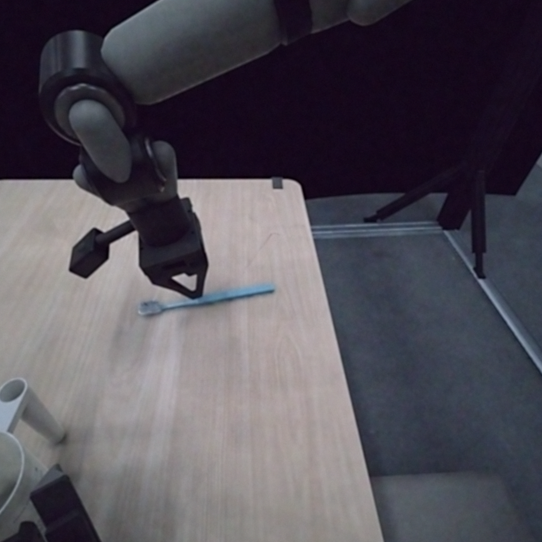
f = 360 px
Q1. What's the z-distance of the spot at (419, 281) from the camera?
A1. ~55.5 inches

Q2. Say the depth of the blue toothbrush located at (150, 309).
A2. ~18.3 inches

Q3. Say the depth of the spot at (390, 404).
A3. ~41.3 inches

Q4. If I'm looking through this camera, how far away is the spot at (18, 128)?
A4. ~50.9 inches

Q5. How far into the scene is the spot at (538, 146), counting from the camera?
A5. ~66.2 inches

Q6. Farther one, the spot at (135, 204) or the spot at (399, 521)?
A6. the spot at (399, 521)

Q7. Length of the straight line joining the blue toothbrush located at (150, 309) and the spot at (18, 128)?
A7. ~49.6 inches

